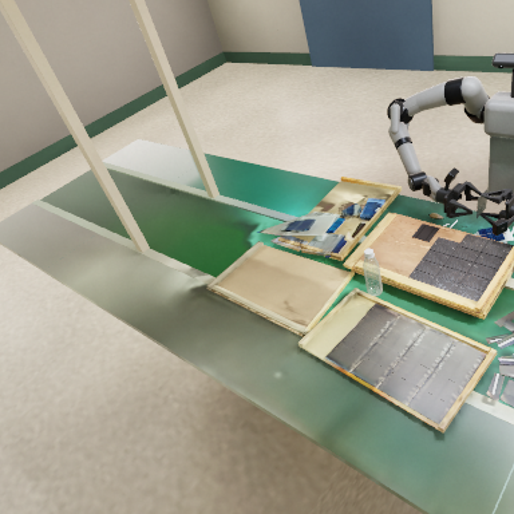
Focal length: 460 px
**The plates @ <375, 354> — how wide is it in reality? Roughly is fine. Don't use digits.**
Thirty-seven centimetres.

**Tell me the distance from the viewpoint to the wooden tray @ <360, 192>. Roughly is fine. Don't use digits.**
Two hundred four centimetres.

